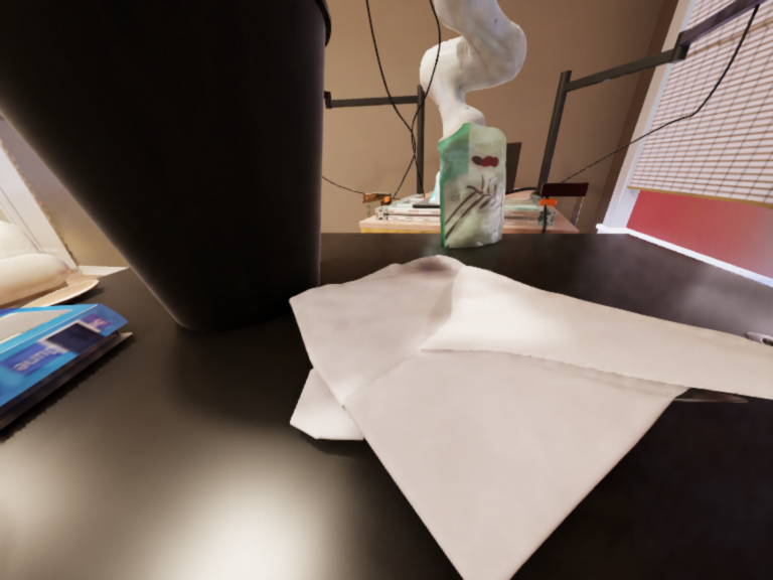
Q: Report the longest visible dimension of the green white pouch at (482, 191). No need to be exact.
A: 21 centimeters
Q: how far away is the green white pouch at (482, 191) from the paper napkin at (580, 336)
No need to be exact.
A: 38 centimeters
Q: Please report the distance between the lens and the paper napkin at (580, 336). No need to be exact.
A: 13 centimeters
